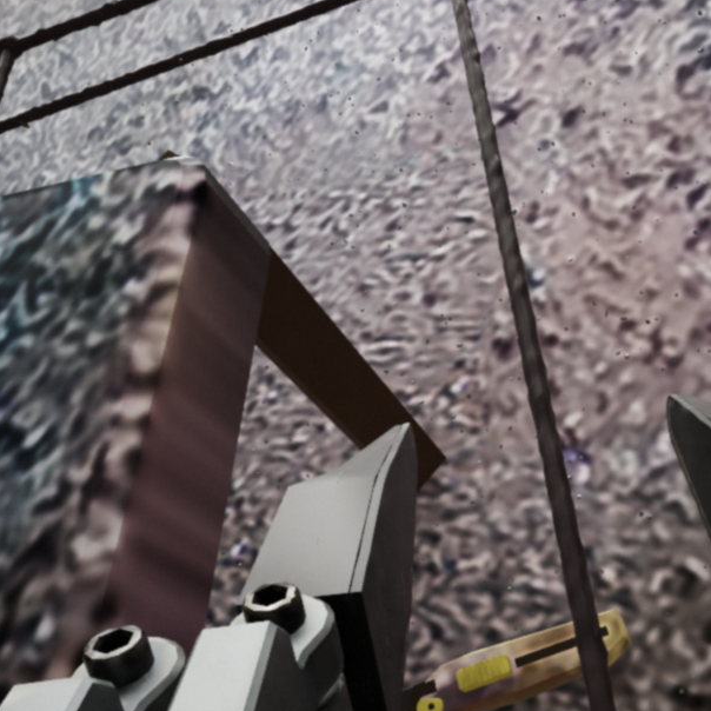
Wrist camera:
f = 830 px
Q1. Ignoring left-right and up-down, how far ahead of the fingers along the gripper's axis is the yellow utility knife @ <500, 669>? [millimeters] Format: JSON
A1. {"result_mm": 179}

Q2. Ignoring left-right and up-down, how far ahead of the fingers along the gripper's axis is the surface at <201, 272>? [millimeters] Format: JSON
A2. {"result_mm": 107}

Q3. Ignoring left-right and up-down, how far ahead of the fingers along the gripper's axis is the surface at <444, 688>? [millimeters] Format: JSON
A3. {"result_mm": 183}

Q4. Ignoring left-right and up-down, how far ahead of the fingers along the gripper's axis is the surface at <145, 602>? [millimeters] Format: JSON
A4. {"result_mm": 34}

Q5. What's the sideways correction so the jaws line up with the surface at <145, 602>? [millimeters] Format: JSON Use signs: + is right.
A5. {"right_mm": -87}

